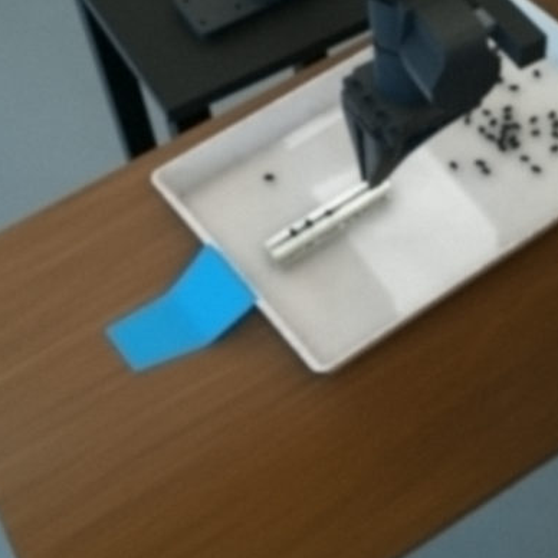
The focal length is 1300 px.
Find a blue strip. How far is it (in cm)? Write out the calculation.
Location: (204, 309)
Opposite edges: (126, 358), (236, 270)
Size in pixels = √((236 − 126)² + (358 − 270)²) = 141 px
Actual size ≈ 11.5 cm
Depth = focal length × actual size ÷ size in pixels = 1300 × 11.5 ÷ 141 = 106.0 cm
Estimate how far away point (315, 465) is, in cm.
98.8
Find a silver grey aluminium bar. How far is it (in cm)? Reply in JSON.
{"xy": [360, 200], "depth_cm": 112.0}
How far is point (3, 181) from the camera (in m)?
2.206
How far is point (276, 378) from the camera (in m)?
1.040
